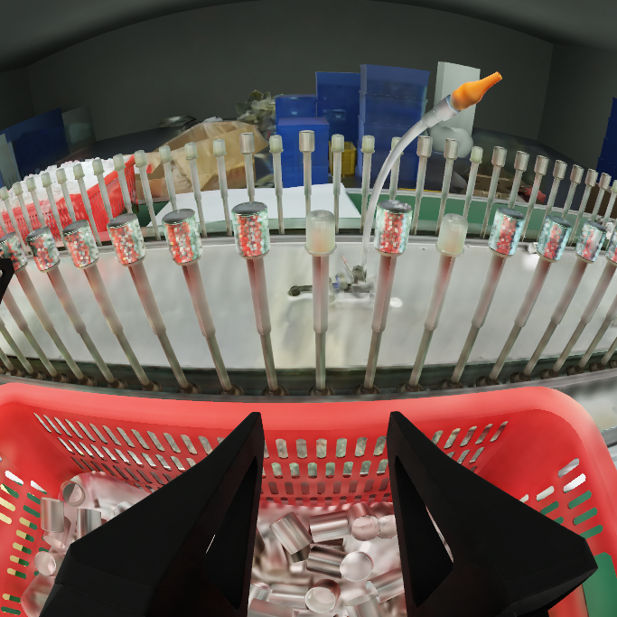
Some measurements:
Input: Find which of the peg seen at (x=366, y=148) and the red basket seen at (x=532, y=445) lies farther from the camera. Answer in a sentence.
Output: It would be the peg.
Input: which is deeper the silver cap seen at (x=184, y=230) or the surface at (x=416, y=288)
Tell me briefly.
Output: Probably the surface at (x=416, y=288).
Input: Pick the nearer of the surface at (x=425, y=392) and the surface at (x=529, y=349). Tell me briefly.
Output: The surface at (x=425, y=392), it seems.
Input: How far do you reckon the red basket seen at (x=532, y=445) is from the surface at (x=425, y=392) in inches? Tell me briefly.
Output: Around 5.2in, point to point.
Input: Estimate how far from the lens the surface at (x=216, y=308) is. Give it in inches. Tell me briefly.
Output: Around 18.6in.
